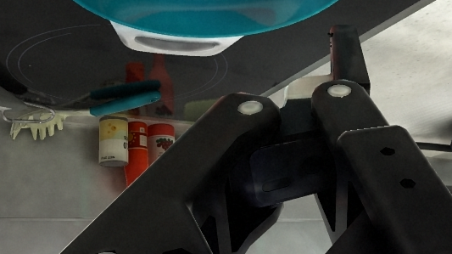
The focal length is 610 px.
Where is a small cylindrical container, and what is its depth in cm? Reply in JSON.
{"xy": [108, 146], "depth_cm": 62.3}
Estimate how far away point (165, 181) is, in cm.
10.0
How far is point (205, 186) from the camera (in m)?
0.101
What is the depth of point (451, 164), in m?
1.002
